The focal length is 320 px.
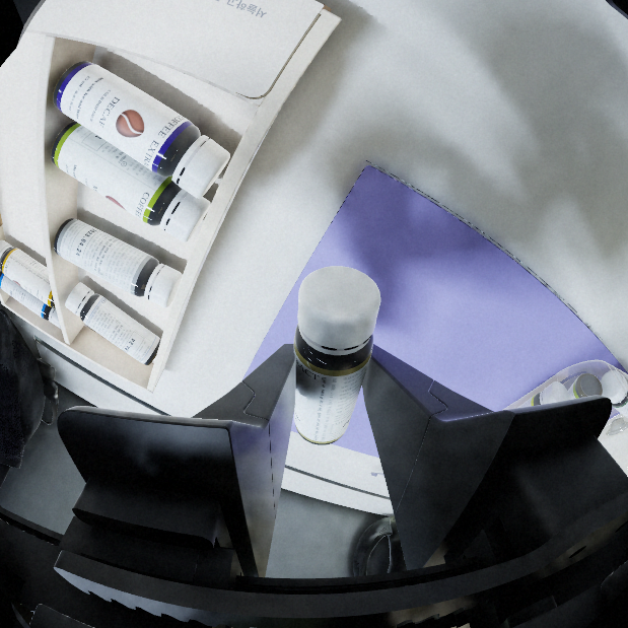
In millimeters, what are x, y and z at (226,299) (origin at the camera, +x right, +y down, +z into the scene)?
(-51, -8, 182)

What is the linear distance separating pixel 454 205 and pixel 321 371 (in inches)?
3.39

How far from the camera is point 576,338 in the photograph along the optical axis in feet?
0.489

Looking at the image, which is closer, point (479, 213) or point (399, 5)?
point (399, 5)

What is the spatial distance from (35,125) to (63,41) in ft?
0.229

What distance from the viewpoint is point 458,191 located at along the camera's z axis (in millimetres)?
112

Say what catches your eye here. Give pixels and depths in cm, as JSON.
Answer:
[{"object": "white bottle", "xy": [87, 101], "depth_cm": 7.6}]

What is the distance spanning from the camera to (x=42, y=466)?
13.31 inches

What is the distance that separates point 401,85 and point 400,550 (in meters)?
0.787

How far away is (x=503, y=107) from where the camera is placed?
8.3 centimetres

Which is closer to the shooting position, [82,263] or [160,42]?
[160,42]

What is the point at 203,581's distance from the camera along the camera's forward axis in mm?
31

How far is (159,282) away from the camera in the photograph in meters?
0.150

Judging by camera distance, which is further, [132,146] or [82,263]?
[82,263]

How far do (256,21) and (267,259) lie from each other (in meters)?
0.109

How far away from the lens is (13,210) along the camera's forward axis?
14.5 cm

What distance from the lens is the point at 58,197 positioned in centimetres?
11.8

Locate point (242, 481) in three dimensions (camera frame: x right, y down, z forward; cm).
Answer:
(-1.0, 2.4, 4.1)
